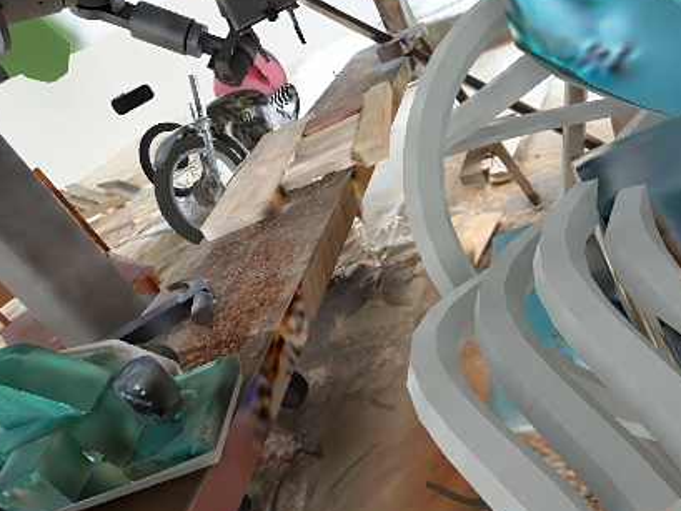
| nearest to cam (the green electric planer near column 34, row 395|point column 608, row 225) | Point column 608, row 225 |
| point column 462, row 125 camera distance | 7 inches |
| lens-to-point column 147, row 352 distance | 21 inches |
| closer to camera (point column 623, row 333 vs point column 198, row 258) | Point column 623, row 333 |
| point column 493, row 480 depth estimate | 3 inches |
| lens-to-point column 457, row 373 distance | 3 inches |
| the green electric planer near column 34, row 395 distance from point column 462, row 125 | 17 inches |
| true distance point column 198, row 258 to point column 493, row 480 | 33 inches |
